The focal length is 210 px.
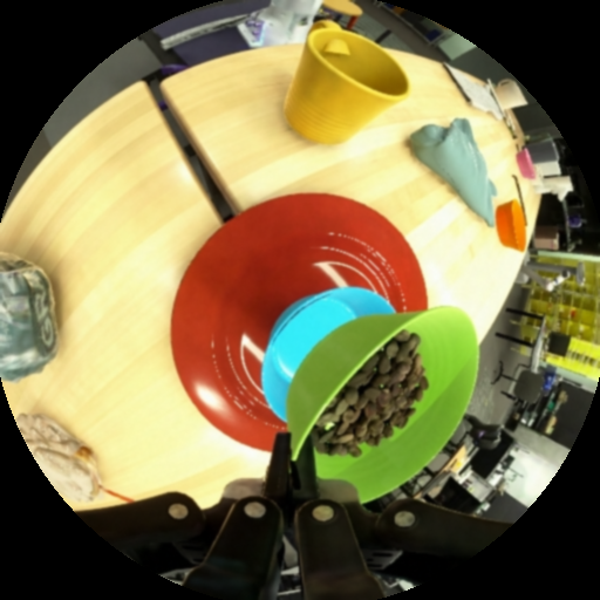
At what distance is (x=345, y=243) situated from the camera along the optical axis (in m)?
0.181

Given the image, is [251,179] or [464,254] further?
[464,254]

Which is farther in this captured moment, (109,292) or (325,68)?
(109,292)

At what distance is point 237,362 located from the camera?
0.175 metres

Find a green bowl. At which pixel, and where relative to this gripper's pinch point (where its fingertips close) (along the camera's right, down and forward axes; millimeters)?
(428, 431), offset (91, 27, 33)

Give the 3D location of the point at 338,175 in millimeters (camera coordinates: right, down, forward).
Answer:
(38, -124, 184)

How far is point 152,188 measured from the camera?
0.137 metres

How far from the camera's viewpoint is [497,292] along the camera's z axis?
1.044 ft

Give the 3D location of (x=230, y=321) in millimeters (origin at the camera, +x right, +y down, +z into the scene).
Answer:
(-57, 18, 167)

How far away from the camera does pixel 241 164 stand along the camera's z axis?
158 millimetres

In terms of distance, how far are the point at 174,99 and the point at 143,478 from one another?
46.9 cm

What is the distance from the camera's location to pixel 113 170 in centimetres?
11.8

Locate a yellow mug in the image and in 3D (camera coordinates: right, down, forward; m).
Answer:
[331,94], at (0.022, -0.145, 0.099)

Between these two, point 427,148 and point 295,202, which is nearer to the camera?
point 295,202

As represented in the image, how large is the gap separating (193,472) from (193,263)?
0.857 ft

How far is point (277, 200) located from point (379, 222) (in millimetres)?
94

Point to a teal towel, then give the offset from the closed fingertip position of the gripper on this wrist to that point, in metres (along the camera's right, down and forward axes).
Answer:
(450, 145), offset (0.179, -0.244, 0.083)

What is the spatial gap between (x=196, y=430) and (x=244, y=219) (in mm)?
215

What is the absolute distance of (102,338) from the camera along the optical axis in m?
0.140

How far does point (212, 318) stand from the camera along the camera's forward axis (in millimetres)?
153

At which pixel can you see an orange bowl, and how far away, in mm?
(510, 226), 249 mm
